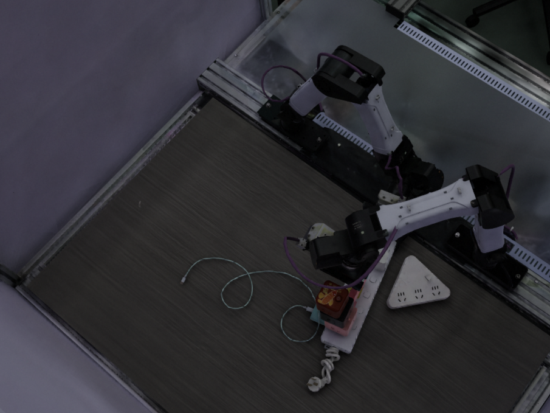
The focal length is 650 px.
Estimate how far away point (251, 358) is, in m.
1.558
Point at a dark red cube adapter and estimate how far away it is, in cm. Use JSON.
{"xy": [333, 306], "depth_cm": 138.2}
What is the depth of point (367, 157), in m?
1.735
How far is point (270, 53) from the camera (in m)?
1.864
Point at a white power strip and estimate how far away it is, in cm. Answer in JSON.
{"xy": [420, 283], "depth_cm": 156.9}
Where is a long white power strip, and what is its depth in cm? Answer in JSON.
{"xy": [370, 292], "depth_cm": 157.4}
